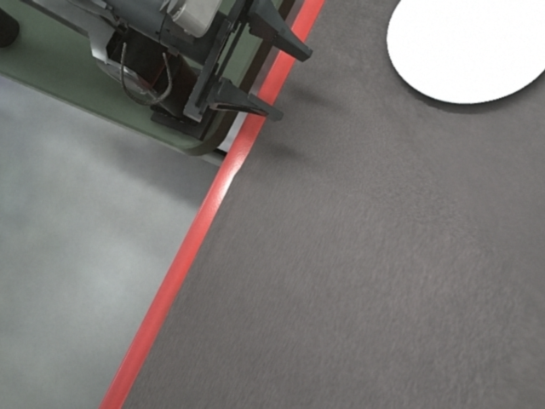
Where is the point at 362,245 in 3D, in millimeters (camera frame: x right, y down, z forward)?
(108, 49, 455)

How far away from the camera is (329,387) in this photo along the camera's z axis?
42.8 cm

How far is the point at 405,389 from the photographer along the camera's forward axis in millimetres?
407

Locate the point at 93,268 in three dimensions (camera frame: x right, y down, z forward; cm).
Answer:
(-69.4, 24.9, 150.0)

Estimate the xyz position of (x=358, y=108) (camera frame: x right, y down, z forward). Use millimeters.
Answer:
(113, -125, 497)

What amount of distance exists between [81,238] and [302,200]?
1.338 metres

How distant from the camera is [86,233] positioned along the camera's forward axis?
154.8cm

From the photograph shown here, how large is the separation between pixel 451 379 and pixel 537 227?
0.614 feet

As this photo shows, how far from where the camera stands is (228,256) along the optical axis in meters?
0.497

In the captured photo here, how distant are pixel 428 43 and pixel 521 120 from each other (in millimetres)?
149

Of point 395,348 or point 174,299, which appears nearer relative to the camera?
point 395,348

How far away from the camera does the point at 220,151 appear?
1224 mm

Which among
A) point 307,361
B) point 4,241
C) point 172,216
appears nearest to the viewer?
point 307,361

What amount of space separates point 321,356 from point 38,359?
1.458 meters

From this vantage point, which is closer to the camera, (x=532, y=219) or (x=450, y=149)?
(x=532, y=219)

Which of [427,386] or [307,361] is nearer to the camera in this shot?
[427,386]

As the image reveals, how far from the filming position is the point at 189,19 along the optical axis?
0.309m

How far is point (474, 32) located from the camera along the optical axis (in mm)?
474

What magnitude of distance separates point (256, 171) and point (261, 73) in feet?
1.284

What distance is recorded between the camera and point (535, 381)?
37.6cm

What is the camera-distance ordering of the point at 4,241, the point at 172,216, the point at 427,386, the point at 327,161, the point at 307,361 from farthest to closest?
the point at 4,241
the point at 172,216
the point at 327,161
the point at 307,361
the point at 427,386

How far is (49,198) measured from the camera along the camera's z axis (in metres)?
1.643

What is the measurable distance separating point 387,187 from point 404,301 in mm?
135
